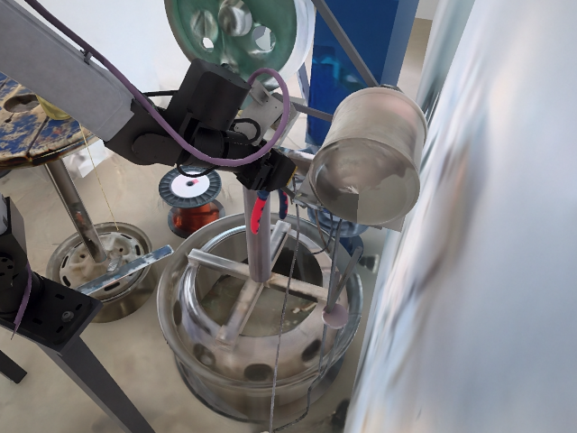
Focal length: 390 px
the camera and the black cable at (334, 351) less than 0.5 m apart? Answer yes or no.
Answer: No
Say the depth of point (329, 178).
Answer: 0.50 m
If you measured from the camera, would point (356, 210) or point (76, 222) be closer?
Answer: Point (356, 210)
Please report how much more distance separates the camera from point (114, 304) than from point (388, 191).
Answer: 0.86 m
Give the depth of point (385, 121) relative to the camera.
Answer: 0.50 m
The black cable at (334, 351) from point (114, 304), distance?
Answer: 0.90 m
Find the depth of point (182, 249).
Answer: 1.30 m
